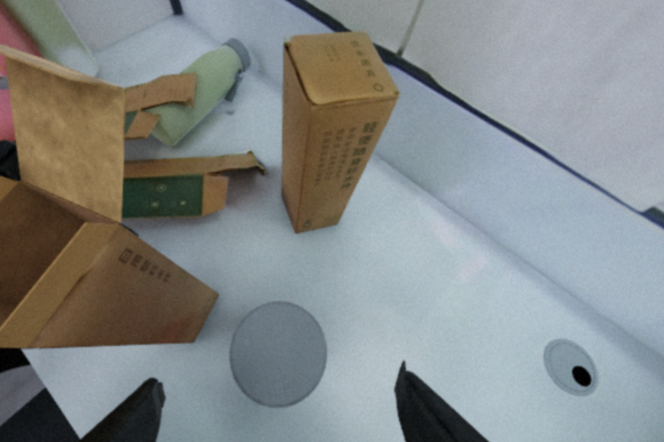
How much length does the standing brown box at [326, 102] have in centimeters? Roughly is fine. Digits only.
19
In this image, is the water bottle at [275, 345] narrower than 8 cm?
Yes.
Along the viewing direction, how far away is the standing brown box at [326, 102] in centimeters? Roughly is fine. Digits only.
16
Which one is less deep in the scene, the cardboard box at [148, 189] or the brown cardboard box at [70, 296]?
brown cardboard box
